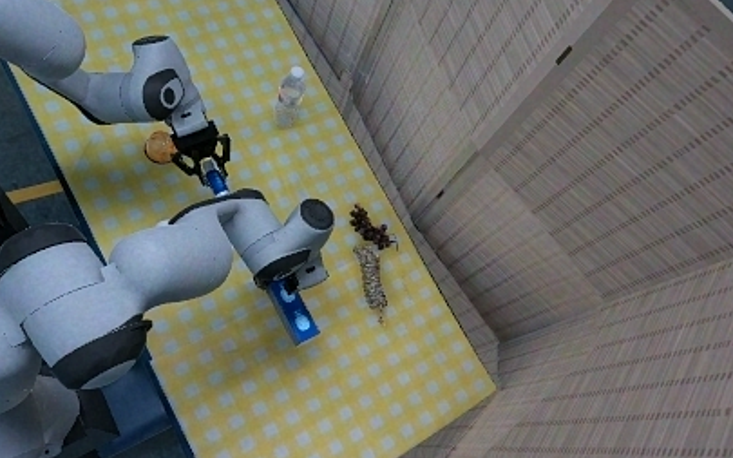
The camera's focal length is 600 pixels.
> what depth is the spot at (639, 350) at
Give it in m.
1.08 metres.
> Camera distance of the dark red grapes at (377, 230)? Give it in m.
1.60 metres.
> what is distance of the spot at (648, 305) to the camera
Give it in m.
1.17 metres.
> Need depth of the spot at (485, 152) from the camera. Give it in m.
1.33 metres.
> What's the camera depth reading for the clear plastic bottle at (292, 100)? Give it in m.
1.54 metres.
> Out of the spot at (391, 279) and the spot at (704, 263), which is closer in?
The spot at (704, 263).
